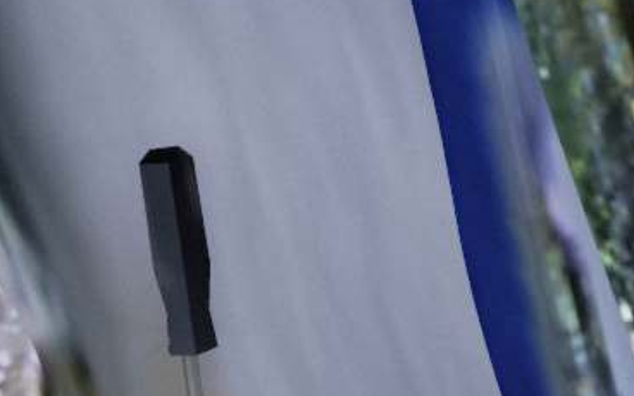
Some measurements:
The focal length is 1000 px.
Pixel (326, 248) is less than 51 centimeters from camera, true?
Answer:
yes
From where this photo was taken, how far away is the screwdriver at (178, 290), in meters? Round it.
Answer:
0.25 meters
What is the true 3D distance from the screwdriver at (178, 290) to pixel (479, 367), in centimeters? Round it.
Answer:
8 centimeters
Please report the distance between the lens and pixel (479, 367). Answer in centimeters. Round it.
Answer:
22 centimeters
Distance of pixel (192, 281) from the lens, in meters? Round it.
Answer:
0.25 meters
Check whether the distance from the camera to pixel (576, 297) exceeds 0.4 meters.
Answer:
no
